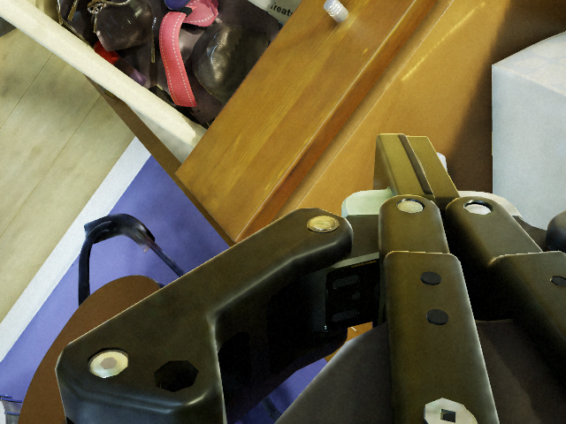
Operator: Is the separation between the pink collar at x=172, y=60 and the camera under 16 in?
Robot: no
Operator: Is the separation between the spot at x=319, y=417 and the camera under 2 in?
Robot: no
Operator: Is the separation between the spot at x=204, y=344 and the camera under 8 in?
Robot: yes
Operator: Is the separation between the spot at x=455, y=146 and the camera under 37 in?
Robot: yes
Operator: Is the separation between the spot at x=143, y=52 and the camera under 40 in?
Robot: yes
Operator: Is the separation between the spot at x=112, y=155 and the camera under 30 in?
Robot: no
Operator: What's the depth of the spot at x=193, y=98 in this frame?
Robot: 25.5 in
